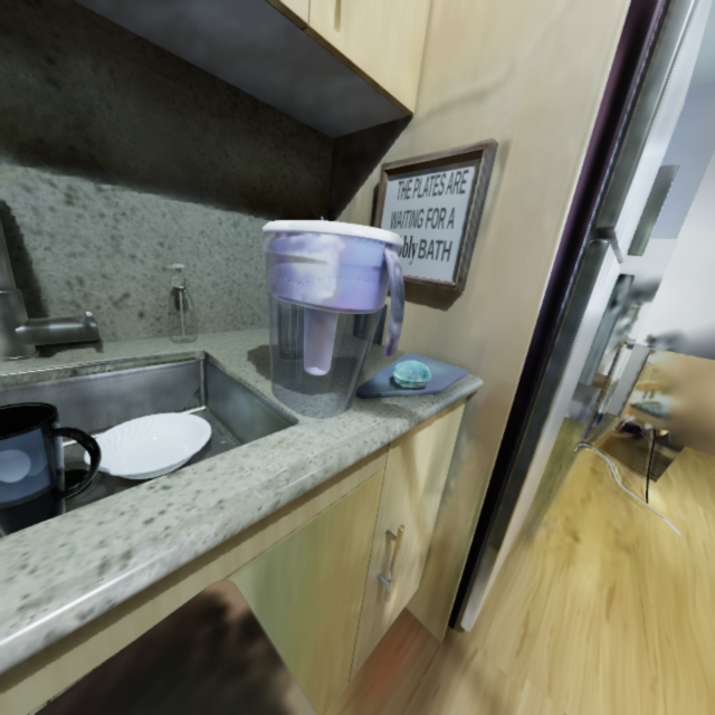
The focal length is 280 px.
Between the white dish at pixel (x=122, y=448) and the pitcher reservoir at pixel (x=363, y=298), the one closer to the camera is the pitcher reservoir.
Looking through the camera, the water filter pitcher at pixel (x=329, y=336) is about 361 millimeters away.
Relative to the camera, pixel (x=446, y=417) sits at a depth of 641 millimeters.
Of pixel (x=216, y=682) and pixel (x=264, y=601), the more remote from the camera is pixel (x=264, y=601).
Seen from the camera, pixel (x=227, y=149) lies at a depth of 683 millimeters.
